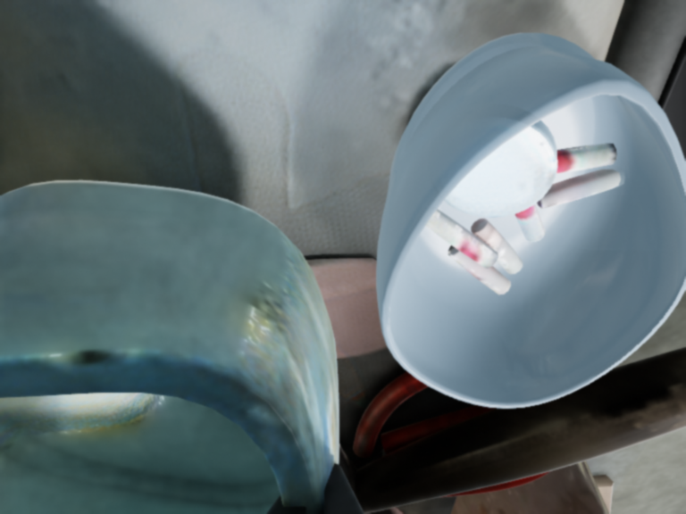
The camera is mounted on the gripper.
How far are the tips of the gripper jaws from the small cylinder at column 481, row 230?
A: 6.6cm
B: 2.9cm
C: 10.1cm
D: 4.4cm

C: 10.1cm

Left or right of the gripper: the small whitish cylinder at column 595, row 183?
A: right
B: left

A: right

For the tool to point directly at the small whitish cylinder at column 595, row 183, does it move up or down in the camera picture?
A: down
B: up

B: up

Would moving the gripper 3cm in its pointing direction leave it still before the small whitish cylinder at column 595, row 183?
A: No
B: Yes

B: Yes

